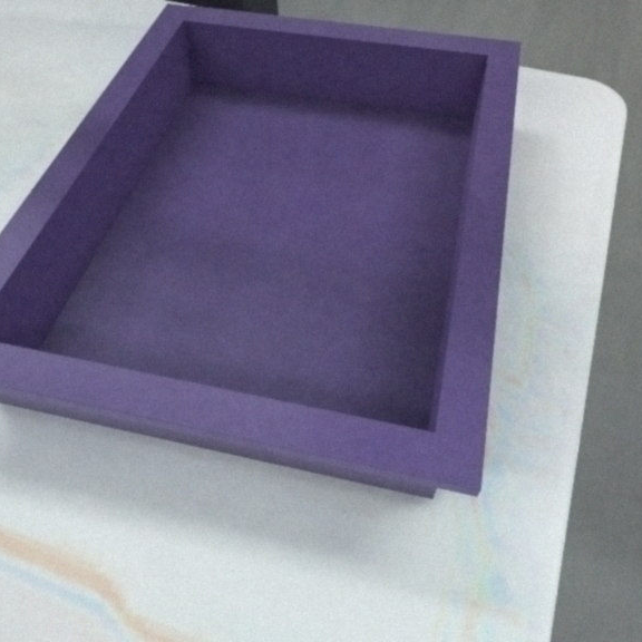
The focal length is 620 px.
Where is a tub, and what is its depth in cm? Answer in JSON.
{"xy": [251, 321], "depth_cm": 37.7}
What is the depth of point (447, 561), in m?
0.298
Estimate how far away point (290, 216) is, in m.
0.429
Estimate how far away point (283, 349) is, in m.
0.365
